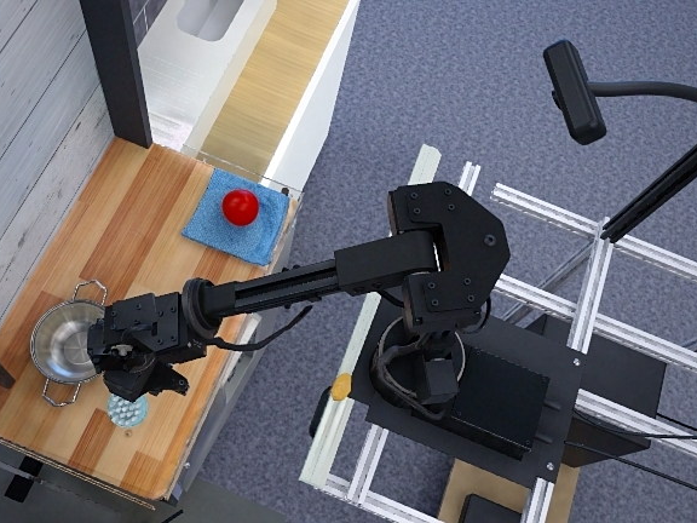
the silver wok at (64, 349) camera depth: 0.81 m
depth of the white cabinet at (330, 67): 1.22 m
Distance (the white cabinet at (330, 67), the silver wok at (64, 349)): 0.66 m
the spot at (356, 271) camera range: 0.52 m
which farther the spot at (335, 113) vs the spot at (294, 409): the spot at (335, 113)
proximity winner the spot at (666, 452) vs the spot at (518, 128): the spot at (666, 452)
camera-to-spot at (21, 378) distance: 0.80 m
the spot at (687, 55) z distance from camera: 1.93 m
